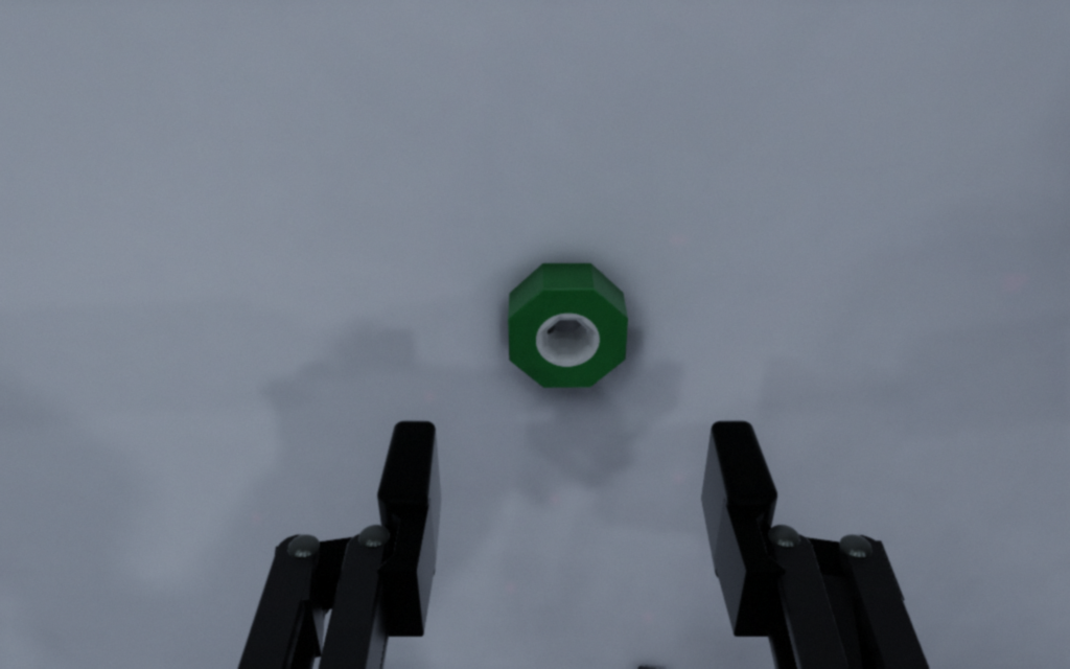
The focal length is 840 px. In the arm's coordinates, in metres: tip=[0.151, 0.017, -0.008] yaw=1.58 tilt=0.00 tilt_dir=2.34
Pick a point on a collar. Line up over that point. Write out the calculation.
Collar: pixel (604, 314)
Going straight down, the gripper lands at: (562, 305)
Offset right in the picture ~ 0.009 m
Offset up in the picture ~ 0.005 m
Picture right, in the arm's axes = (cos(yaw), sin(yaw)) = (cos(1.58), sin(1.58)) = (-0.009, 1.000)
Picture up, in the arm's axes = (-sin(yaw), cos(yaw)) = (-1.000, -0.009)
Move = offset right * picture right + offset up * picture up = 0.009 * (-0.009, 1.000) + 0.005 * (-1.000, -0.009) = (-0.005, 0.009) m
Target = tip + move = (0.151, 0.017) + (-0.005, 0.009) = (0.146, 0.026) m
Length of the move = sqrt((-0.005)**2 + 0.009**2) = 0.010 m
Lined up before the move (within 0.02 m)? 0.010 < 0.02, so yes
